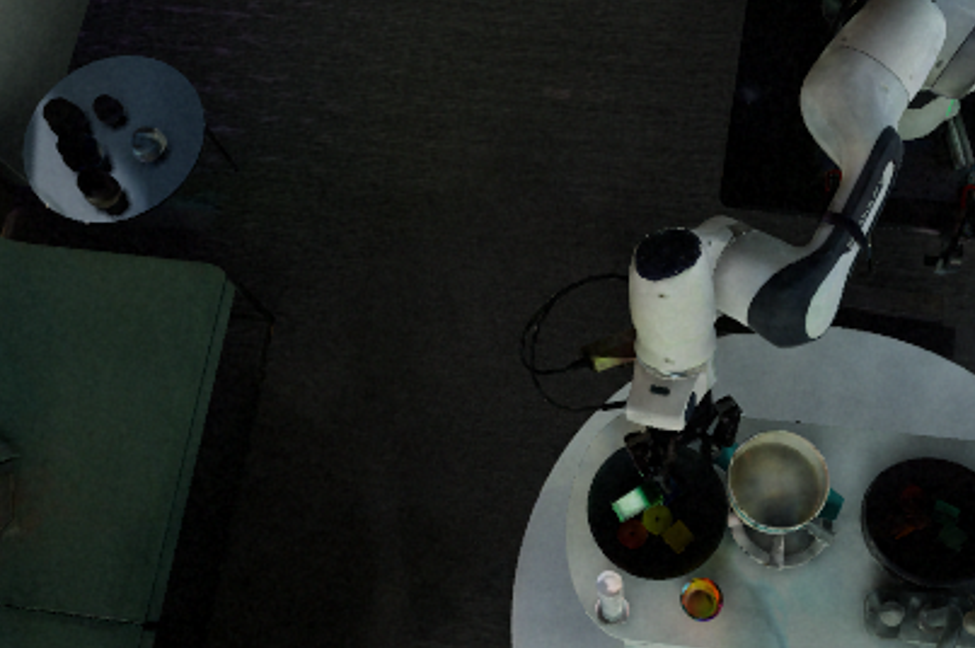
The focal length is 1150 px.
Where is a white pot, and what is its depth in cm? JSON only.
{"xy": [785, 494], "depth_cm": 145.9}
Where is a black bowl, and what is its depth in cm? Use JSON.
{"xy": [656, 564], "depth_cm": 143.0}
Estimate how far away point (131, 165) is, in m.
2.692
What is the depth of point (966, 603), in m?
1.411
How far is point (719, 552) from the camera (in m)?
1.468
